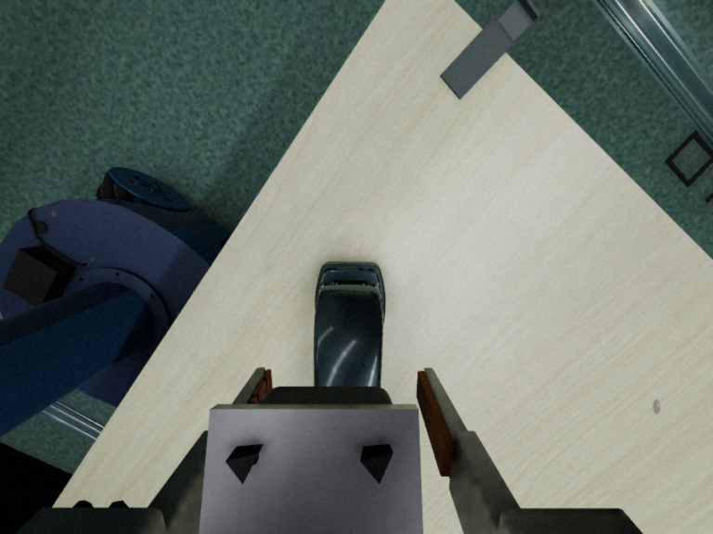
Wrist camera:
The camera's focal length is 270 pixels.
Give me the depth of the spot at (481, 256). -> The distance between the lens and the spot at (481, 256) is 8.0 in.
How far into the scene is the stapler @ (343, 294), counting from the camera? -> The scene depth at the stapler @ (343, 294) is 6.6 in.
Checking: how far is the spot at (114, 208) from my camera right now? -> The spot at (114, 208) lies at roughly 23.0 in from the camera.
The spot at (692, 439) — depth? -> The scene depth at the spot at (692, 439) is 9.7 in.
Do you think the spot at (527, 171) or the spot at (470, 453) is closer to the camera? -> Of the spot at (527, 171) and the spot at (470, 453), the lower depth value goes to the spot at (470, 453).
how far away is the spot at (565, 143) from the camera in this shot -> The scene depth at the spot at (565, 143) is 7.3 in.
